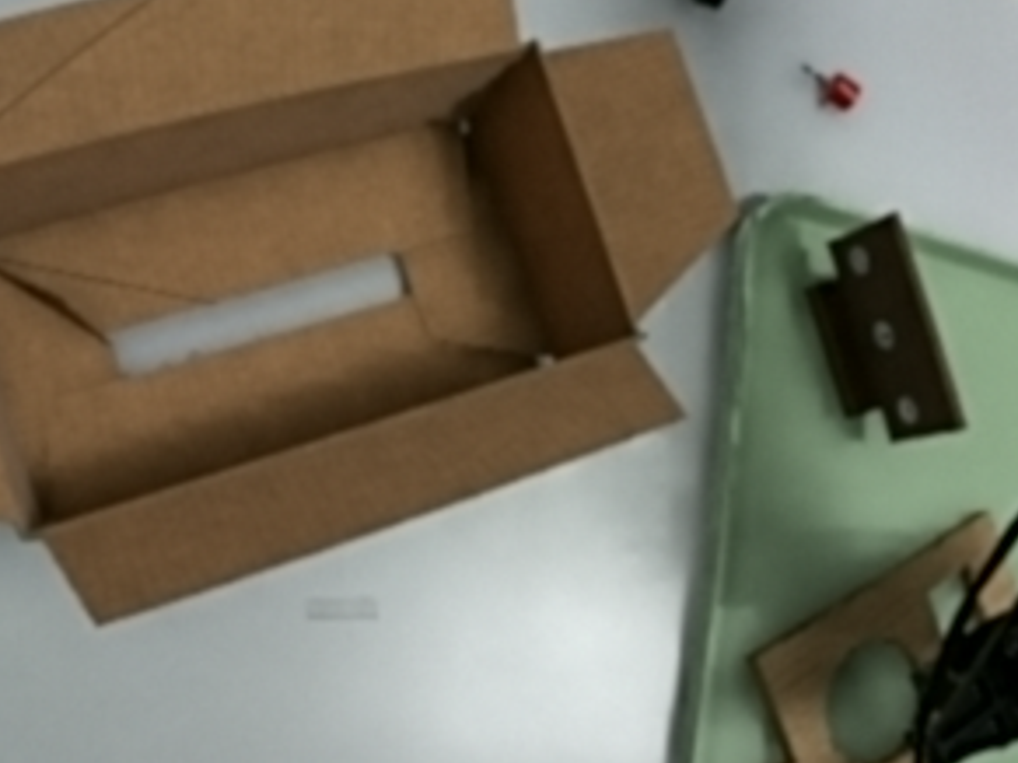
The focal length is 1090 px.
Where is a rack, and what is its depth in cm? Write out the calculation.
Position in the image: (883, 355)
Opposite edges: (844, 234), (913, 440)
Size in the image = √((913 - 844)² + (440 - 234)²) = 217 px
True size ≈ 10.6 cm
Depth = focal length × true size / size in the image = 1090 × 10.6 / 217 = 53.2 cm
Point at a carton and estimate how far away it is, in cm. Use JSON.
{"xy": [571, 197], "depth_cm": 42.4}
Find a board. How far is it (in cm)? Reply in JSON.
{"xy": [792, 666], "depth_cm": 48.2}
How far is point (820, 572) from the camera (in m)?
0.514
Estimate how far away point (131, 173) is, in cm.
39.4
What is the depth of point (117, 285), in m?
0.424
